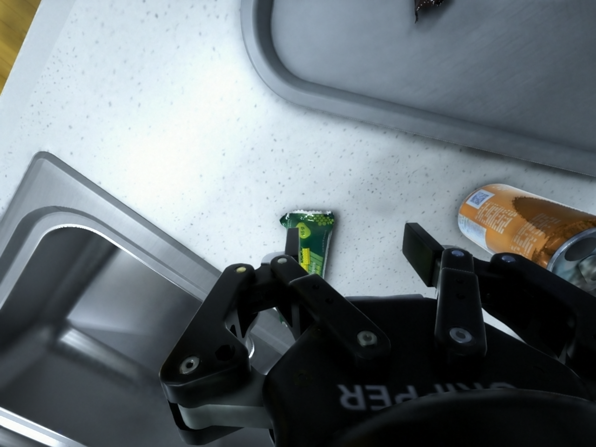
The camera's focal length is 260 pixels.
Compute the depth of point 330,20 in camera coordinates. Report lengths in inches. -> Roughly 7.9 in
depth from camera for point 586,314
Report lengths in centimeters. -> Roughly 8.0 cm
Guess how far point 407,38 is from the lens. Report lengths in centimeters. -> Roughly 20.4 cm
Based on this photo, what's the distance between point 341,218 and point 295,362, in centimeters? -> Roughly 19.8 cm
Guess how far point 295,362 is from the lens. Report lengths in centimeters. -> Roughly 7.5 cm
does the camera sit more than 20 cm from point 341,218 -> Yep
